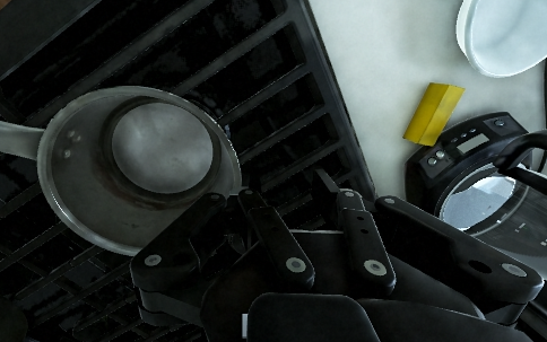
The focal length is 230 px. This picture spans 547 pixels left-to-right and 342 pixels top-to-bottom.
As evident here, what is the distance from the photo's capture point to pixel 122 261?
0.33m

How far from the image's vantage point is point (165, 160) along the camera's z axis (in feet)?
0.80

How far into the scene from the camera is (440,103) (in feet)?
1.06

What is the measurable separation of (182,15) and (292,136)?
18.7 centimetres

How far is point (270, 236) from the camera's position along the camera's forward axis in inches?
3.39

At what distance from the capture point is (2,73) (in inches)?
6.76

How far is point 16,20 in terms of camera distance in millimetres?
161

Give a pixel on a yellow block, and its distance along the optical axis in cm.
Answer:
[436,108], 32.5 cm

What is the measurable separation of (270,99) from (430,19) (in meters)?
0.21

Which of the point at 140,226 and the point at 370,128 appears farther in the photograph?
the point at 370,128

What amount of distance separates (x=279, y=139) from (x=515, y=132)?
0.33m

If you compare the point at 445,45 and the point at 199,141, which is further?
the point at 445,45

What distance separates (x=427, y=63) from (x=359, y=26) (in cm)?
11.0

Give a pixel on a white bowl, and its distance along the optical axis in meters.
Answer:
[515, 3], 0.315 meters

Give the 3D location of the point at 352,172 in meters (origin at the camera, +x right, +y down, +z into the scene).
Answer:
(0.098, 0.001, 0.322)

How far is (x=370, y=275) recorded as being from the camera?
0.07m

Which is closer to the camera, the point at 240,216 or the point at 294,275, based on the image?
the point at 294,275

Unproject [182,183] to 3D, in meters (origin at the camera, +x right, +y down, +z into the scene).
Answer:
(-0.112, 0.015, 0.261)

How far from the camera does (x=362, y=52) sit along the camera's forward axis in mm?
293

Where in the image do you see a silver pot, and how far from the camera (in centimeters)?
[84,158], 19.0 centimeters
